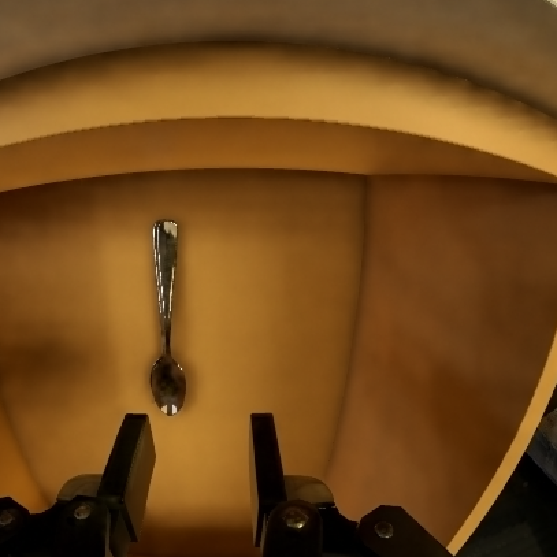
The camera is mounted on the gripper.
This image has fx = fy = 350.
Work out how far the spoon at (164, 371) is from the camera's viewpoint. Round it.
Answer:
Maybe 27 cm.
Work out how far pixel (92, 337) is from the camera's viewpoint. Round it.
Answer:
Maybe 26 cm.
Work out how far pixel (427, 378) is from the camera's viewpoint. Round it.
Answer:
Maybe 17 cm.
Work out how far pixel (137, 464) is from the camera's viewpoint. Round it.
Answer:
Maybe 8 cm.
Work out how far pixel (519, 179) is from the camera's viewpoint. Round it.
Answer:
Maybe 11 cm.
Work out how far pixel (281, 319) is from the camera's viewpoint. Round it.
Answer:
Maybe 28 cm.
